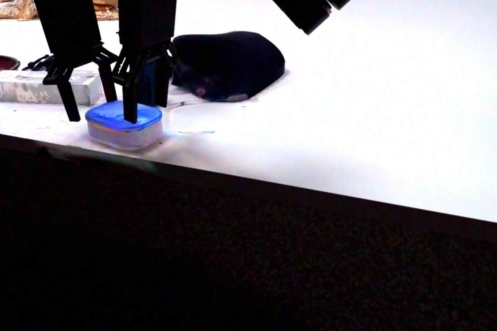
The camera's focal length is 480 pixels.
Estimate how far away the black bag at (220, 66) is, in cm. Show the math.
Physical span ~ 25.9 cm
Edge pixels: (174, 66), (284, 66)
Span in pixels = 284 - 174 = 110 px
Distance = focal length * physical span / span in pixels = 480 * 25.9 / 110 = 113.0 cm
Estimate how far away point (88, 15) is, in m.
0.823
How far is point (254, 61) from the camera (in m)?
1.081
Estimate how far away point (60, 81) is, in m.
0.798
